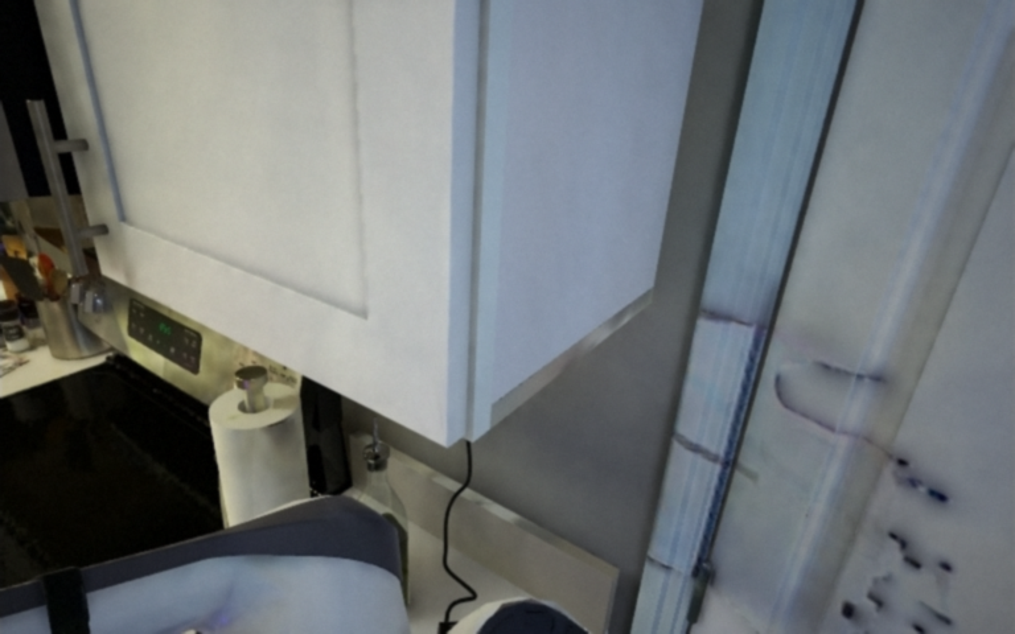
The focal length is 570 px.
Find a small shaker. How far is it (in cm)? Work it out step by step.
Position in the image: (12, 318)
Edges: (4, 300), (20, 352)
Span in pixels = √((20 − 4)² + (352 − 300)²) = 54 px
Real span ≈ 12.7 cm
Distance = focal length × real span ÷ span in pixels = 570 × 12.7 ÷ 54 = 134.1 cm
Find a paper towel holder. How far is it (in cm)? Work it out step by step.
Position in the image: (251, 379)
Edges: (251, 366), (251, 413)
Span in pixels = 413 − 366 = 47 px
Real span ≈ 5.7 cm
Distance = focal length × real span ÷ span in pixels = 570 × 5.7 ÷ 47 = 69.1 cm
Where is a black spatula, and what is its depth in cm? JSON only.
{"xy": [20, 272], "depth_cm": 118.2}
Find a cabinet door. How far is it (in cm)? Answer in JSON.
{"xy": [286, 189], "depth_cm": 37.4}
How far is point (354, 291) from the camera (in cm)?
36.6
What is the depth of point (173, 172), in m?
0.45
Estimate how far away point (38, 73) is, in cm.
50.7
